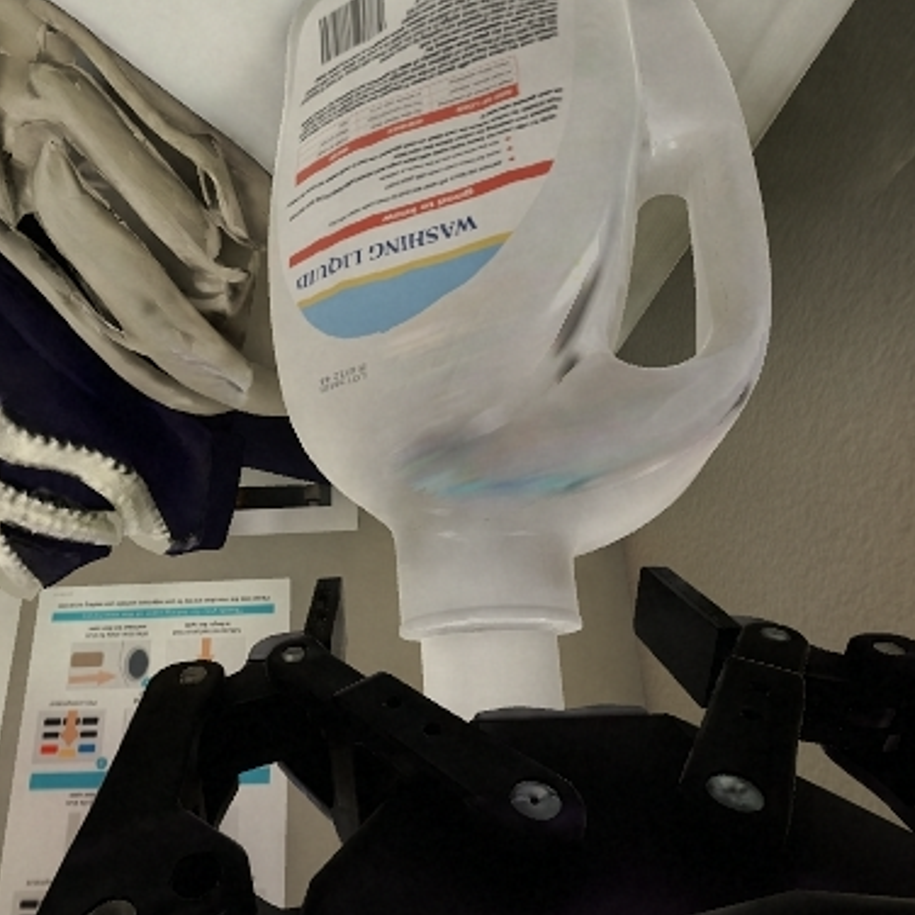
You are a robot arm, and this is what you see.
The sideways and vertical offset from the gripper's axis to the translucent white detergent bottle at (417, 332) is 1.9 cm to the left and 7.4 cm up.
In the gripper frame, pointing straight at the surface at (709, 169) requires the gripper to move up.
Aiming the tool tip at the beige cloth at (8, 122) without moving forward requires 19.3 cm to the left and 16.3 cm up.
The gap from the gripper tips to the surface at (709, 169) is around 16.5 cm.
